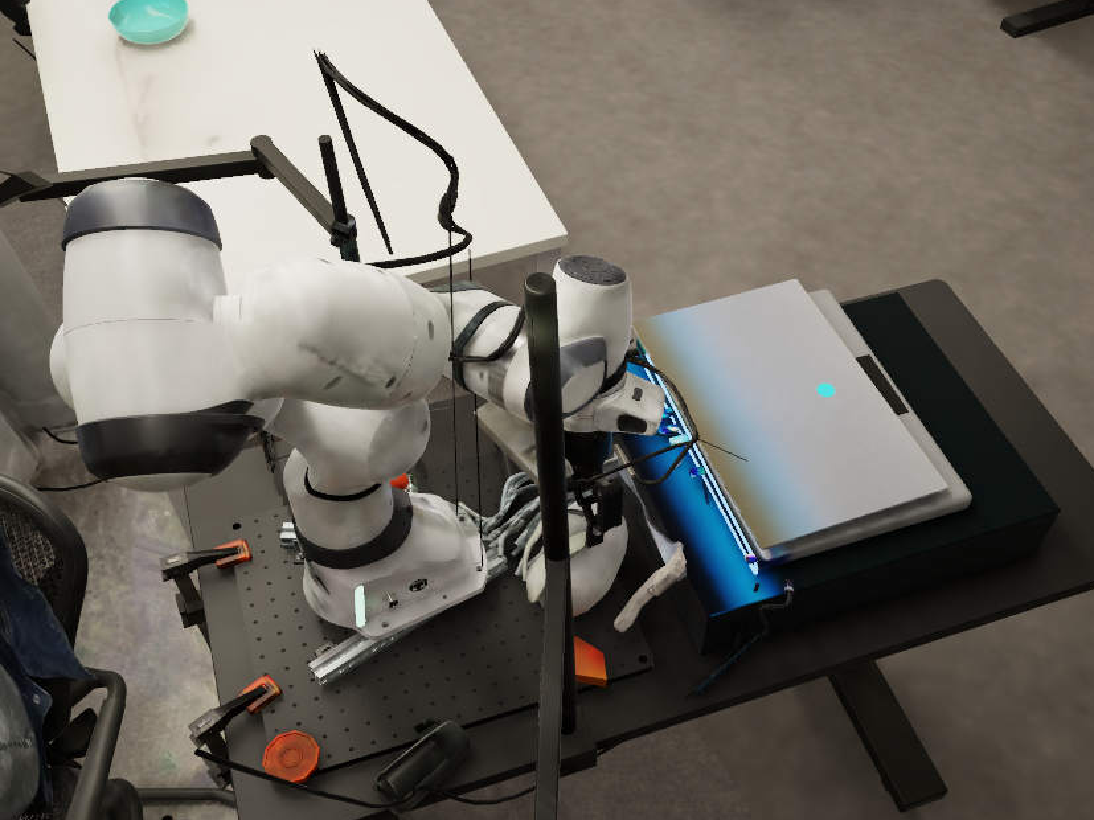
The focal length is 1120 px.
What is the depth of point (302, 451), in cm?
109.1
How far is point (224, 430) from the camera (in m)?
0.764
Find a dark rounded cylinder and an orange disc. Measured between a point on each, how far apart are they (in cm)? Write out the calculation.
Dark rounded cylinder: pixel (450, 750), depth ≈ 124.7 cm
Orange disc: pixel (294, 758), depth ≈ 126.1 cm
Gap in the image plane ≈ 17.8 cm
Depth gap = 126.1 − 124.7 = 1.4 cm
Distance = √(gap in the image plane² + depth gap²) = √(17.8² + 1.4²) = 17.9 cm
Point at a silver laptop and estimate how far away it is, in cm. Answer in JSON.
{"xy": [794, 356], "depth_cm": 149.0}
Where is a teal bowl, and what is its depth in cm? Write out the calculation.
Pixel: (136, 12)
Opposite edges: (108, 17), (189, 17)
Apparent size = 189 − 108 = 81 px
Physical size ≈ 15.8 cm
Distance = focal length × physical size / apparent size = 1120 × 15.8 / 81 = 218.5 cm
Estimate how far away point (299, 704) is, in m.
1.311
